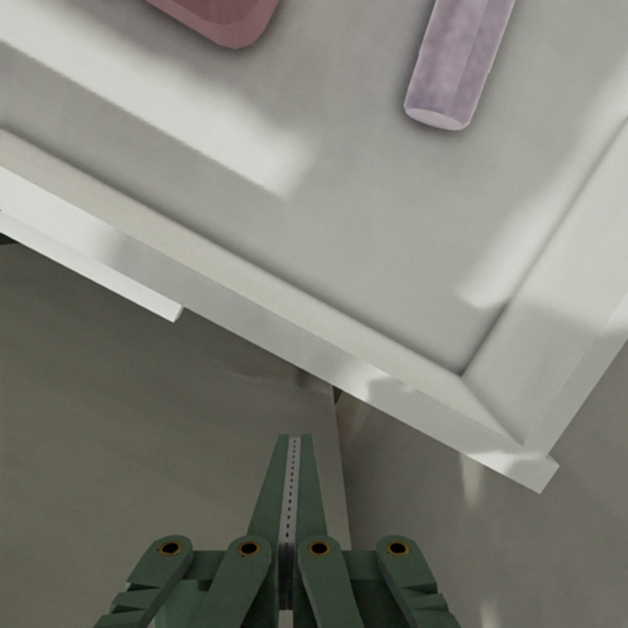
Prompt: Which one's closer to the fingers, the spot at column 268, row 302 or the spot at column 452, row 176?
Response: the spot at column 268, row 302

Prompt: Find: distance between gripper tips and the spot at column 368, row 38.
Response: about 9.0in

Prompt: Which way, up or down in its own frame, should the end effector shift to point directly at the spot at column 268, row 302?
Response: up

